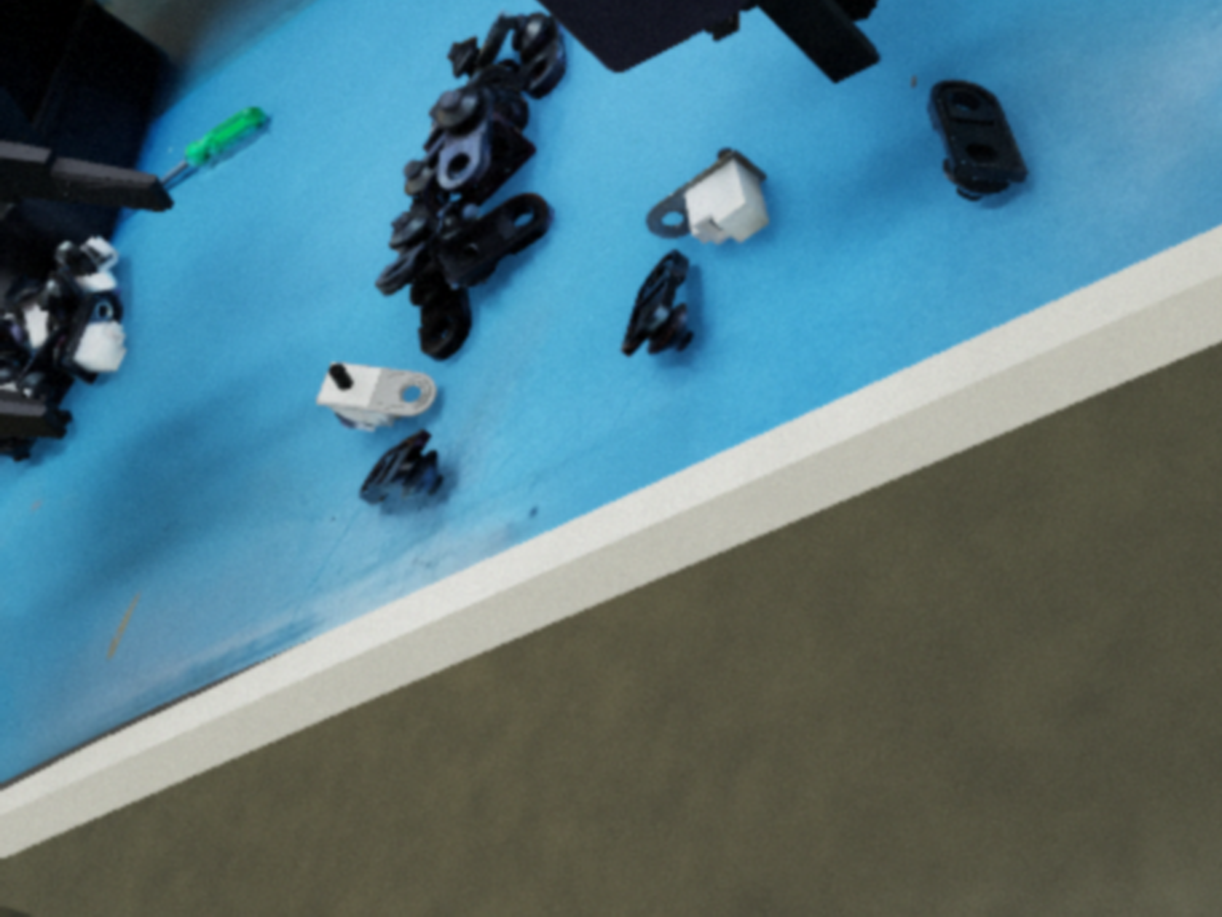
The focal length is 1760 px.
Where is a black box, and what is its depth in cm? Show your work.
Pixel: (105, 84)
Opposite edges: (72, 79), (154, 115)
Apparent size = √((154 − 72)² + (115 − 79)²) = 90 px
Real size ≈ 4.8 cm
Distance from the camera = focal length × real size / apparent size = 1760 × 4.8 / 90 = 93.9 cm
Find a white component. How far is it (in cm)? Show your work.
Pixel: (357, 387)
Opposite edges: (319, 391), (431, 406)
Apparent size = √((431 − 319)² + (406 − 391)²) = 113 px
Real size ≈ 4.0 cm
Distance from the camera = focal length × real size / apparent size = 1760 × 4.0 / 113 = 62.3 cm
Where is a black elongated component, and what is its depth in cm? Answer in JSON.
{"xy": [987, 170], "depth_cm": 46.6}
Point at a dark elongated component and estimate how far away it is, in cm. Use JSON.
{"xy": [462, 138], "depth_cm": 64.5}
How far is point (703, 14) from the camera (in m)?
0.412
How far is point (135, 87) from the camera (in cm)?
94.0
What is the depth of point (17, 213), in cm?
85.5
